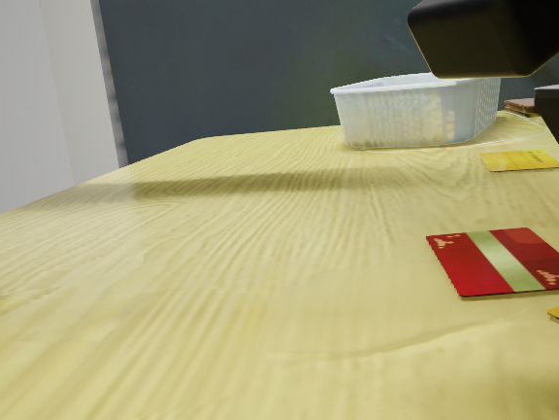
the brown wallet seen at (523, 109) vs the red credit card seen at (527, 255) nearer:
red credit card
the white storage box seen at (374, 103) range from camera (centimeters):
64
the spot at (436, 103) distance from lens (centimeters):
62
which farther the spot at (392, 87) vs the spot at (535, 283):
spot at (392, 87)
